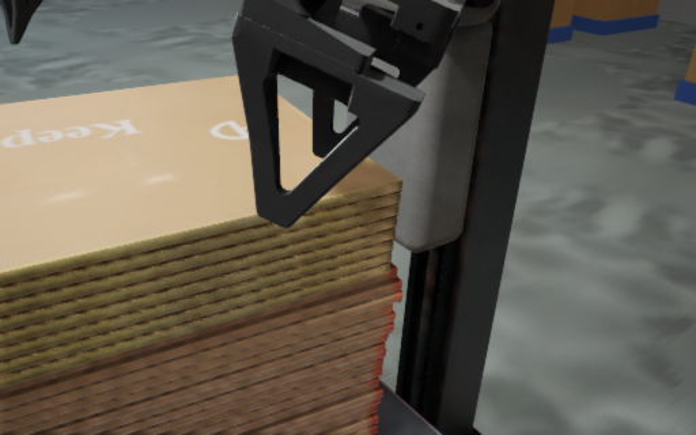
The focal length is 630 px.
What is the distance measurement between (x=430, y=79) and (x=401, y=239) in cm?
20.8

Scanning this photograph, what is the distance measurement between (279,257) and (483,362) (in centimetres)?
77.9

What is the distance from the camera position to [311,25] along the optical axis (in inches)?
7.97

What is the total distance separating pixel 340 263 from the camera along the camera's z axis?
1.243 ft

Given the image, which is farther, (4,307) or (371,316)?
(371,316)

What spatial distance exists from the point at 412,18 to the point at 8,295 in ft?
0.716

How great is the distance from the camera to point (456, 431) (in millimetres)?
1097

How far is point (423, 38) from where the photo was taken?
21.3 centimetres

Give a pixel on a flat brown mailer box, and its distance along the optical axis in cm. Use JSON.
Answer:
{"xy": [249, 283], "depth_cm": 35.2}

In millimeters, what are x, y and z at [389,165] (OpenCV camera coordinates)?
(51, -64, 776)

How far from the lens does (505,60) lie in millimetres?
782

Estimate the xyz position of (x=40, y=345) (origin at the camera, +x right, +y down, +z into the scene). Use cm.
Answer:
(-14.9, 6.2, 30.8)

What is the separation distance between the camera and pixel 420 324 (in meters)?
0.996

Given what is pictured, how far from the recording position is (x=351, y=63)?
0.670 feet

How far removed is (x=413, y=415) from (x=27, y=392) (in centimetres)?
31.4

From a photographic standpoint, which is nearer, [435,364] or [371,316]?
[371,316]

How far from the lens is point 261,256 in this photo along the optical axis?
34.8cm

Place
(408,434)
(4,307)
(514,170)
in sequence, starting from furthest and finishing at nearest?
(514,170) → (408,434) → (4,307)
